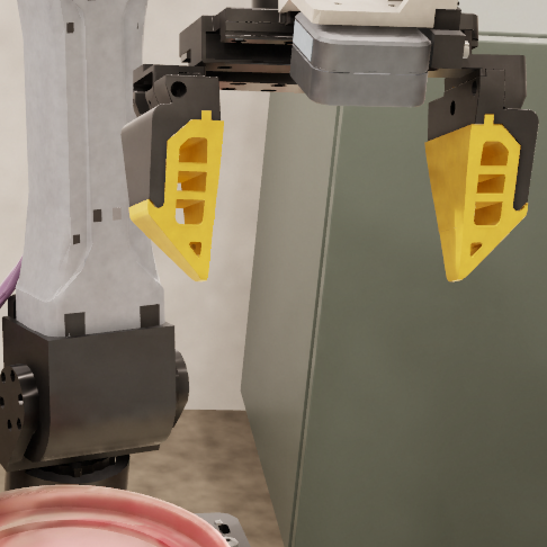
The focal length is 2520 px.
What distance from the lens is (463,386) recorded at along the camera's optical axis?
2.865 metres

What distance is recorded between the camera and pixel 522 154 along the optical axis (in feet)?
3.109

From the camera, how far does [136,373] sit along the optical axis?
1219mm

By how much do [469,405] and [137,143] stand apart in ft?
6.468

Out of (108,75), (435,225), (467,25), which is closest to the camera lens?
(467,25)

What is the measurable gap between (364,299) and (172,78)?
189.7 cm

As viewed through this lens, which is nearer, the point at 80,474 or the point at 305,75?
the point at 305,75

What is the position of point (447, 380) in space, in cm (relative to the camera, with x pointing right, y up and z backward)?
(19.7, -12.2, -285.9)

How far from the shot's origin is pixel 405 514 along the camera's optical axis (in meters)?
2.925

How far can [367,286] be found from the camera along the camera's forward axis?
2.795 m

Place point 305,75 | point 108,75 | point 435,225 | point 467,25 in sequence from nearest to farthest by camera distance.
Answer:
point 305,75
point 467,25
point 108,75
point 435,225

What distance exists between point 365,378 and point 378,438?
0.261ft

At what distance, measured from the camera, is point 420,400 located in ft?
9.398

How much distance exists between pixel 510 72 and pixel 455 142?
0.121 feet

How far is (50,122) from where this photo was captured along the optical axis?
1194 millimetres

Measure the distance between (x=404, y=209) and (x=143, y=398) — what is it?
1.558 metres

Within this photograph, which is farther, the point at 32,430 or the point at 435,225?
the point at 435,225

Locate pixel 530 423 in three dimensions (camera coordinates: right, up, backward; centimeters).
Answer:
(29.6, -17.3, -289.8)

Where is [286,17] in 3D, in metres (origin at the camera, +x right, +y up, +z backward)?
(0.005, 0.094, -0.924)

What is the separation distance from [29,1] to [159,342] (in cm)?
17.6

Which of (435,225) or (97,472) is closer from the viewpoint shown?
(97,472)

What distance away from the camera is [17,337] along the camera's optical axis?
1.232 m

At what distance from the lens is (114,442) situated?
4.036ft
